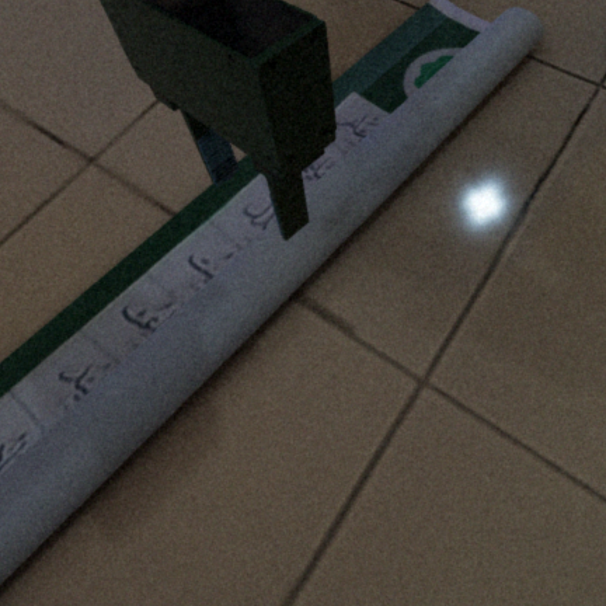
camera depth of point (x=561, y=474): 38.2 cm
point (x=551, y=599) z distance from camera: 35.3 cm
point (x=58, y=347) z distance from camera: 43.5 cm
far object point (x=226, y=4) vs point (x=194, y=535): point (x=194, y=535)
